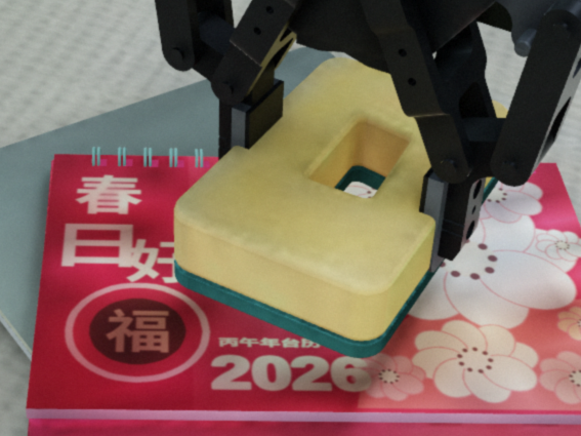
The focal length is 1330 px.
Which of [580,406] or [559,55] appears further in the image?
[580,406]

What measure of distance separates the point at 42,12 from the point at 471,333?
314 millimetres

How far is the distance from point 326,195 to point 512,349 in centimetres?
10.8

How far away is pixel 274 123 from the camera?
434 mm

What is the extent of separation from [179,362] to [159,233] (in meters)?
0.069

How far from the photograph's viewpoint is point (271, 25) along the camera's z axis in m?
0.382

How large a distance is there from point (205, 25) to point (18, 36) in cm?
26.6

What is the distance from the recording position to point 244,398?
444 millimetres

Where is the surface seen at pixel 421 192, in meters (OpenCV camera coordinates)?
(0.039, -0.008, 0.397)

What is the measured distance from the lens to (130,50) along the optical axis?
655mm

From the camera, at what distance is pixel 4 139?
1.943 feet

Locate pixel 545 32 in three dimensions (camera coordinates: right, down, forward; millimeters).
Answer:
(66, -48, 345)

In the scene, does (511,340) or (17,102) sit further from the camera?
(17,102)

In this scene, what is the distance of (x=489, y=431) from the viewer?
1.463ft

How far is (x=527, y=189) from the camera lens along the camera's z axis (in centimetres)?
54.3

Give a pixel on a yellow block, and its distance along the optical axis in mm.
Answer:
(357,256), 384 mm

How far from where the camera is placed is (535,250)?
1.682ft

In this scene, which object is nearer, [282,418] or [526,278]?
[282,418]
